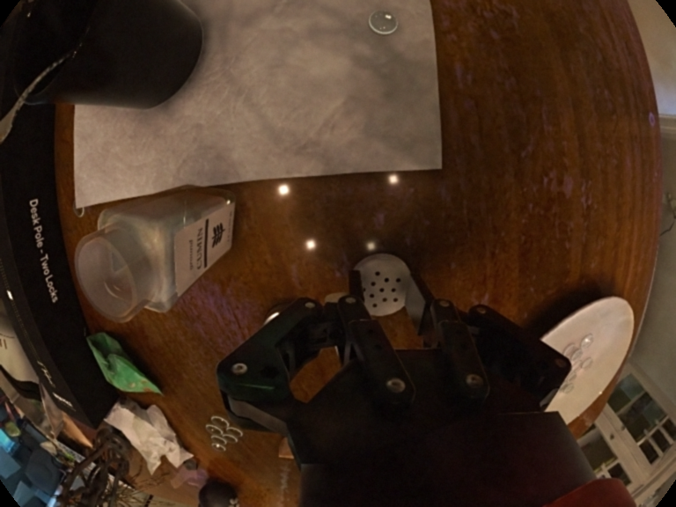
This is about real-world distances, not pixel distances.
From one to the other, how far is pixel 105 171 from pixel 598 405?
0.701m

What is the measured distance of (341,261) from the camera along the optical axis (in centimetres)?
18.7

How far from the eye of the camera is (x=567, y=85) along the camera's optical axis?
0.444ft

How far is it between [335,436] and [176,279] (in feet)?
0.302

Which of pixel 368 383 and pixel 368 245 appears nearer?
pixel 368 383

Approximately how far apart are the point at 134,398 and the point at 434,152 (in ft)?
1.356

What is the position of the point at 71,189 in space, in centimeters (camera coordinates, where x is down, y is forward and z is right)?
(-5.8, 16.7, -24.1)

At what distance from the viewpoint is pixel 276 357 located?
86mm

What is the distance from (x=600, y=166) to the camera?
15.5 centimetres

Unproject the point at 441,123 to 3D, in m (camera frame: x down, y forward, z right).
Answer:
(-0.081, 0.154, 0.065)

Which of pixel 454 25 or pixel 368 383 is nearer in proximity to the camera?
pixel 368 383

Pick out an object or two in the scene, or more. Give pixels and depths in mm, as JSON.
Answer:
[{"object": "bottle", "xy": [156, 252], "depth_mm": 94}, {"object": "white crumpled paper", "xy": [157, 436], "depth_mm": 244}, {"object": "clear round disc", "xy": [385, 26], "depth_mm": 125}]

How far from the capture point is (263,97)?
149mm

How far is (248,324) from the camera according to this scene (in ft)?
0.676

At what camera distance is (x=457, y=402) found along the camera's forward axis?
0.235 ft

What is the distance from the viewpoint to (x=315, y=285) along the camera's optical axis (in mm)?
193

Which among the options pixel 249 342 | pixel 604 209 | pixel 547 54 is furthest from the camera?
pixel 604 209

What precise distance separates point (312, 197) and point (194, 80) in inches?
4.54
